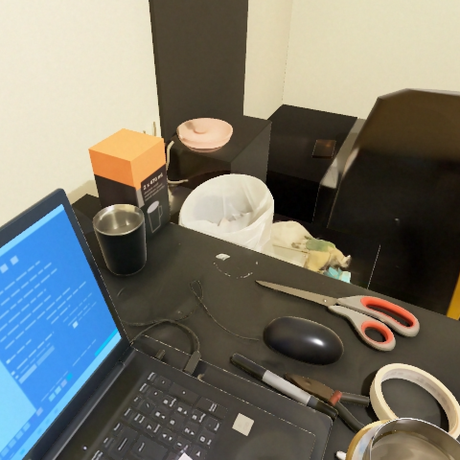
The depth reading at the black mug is 0.581 metres.
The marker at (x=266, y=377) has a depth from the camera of 0.487 metres.
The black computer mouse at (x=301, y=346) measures 0.055 metres across.
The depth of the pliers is 0.479 metres.
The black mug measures 0.071 metres across.
